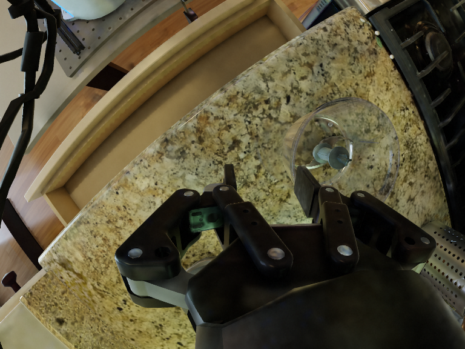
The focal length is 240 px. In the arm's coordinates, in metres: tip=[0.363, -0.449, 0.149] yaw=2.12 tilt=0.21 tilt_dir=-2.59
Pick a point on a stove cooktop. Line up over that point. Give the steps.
Stove cooktop: pixel (439, 142)
Spot straight below the gripper: (246, 152)
Offset right in the picture ~ 0.355 m
Offset up in the picture ~ 0.041 m
Picture right, in the arm's axes = (cos(yaw), sin(yaw)) = (cos(2.12), sin(2.12)) = (-0.522, 0.853)
Picture up, in the arm's axes = (-sin(yaw), cos(yaw)) = (-0.853, -0.522)
Move = offset right * picture right + offset up * picture up = 0.355 * (-0.522, 0.853) + 0.041 * (-0.853, -0.522) = (-0.220, 0.281) m
New position = tip + move = (0.363, -0.449) + (-0.220, 0.281) = (0.143, -0.168) m
Distance to move = sqrt((-0.220)**2 + 0.281**2) = 0.357 m
Already lined up (within 0.02 m)? 0.357 >= 0.02, so no
